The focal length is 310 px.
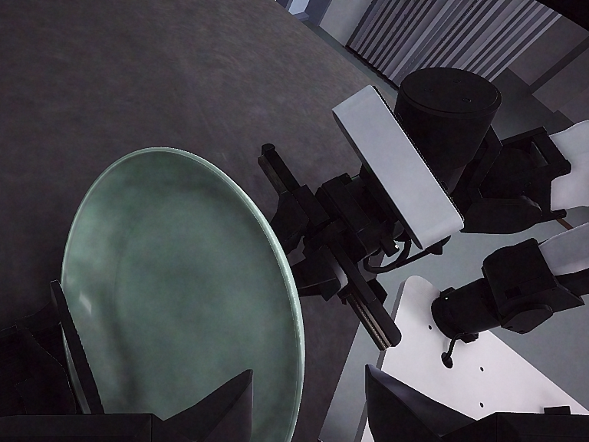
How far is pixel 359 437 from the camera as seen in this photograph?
0.981 feet

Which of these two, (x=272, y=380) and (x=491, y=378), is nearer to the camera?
(x=272, y=380)

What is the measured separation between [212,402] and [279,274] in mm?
76

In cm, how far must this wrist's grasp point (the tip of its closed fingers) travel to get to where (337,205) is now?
11.4

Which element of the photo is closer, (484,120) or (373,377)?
(373,377)

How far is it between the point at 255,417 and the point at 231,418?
0.098 m

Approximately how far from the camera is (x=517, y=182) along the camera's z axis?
0.219m

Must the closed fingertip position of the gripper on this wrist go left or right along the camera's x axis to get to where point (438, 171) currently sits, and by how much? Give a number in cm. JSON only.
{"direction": "right", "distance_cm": 9.2}

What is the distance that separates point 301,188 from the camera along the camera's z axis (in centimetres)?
21.4

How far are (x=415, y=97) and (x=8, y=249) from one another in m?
0.323

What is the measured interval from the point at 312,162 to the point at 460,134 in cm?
31.6

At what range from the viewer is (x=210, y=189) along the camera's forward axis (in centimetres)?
17.8

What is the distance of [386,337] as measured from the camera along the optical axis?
20.3cm

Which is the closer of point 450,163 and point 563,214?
point 450,163

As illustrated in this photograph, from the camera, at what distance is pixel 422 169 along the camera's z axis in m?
0.150

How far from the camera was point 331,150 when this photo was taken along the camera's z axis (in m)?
0.531

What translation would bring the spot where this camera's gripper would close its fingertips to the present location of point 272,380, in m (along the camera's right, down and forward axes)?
(-0.017, 0.022, 0.043)

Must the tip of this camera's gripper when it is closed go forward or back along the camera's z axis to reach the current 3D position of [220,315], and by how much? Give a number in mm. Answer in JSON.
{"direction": "forward", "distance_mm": 60}

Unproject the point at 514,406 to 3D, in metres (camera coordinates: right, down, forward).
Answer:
(0.290, 0.245, 0.407)

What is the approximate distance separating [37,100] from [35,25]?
0.135m

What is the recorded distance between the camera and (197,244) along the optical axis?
18.5 centimetres

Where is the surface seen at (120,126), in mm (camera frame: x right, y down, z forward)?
(-203, -109, 358)

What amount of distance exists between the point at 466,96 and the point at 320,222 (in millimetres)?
118

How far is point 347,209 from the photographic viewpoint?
202 mm

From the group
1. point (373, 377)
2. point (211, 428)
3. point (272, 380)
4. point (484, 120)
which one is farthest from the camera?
point (484, 120)

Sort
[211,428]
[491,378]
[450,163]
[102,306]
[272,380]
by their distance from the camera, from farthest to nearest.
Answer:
[491,378] → [102,306] → [450,163] → [272,380] → [211,428]

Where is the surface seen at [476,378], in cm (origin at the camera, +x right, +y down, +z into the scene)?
(23.8, 20.6, 40.3)
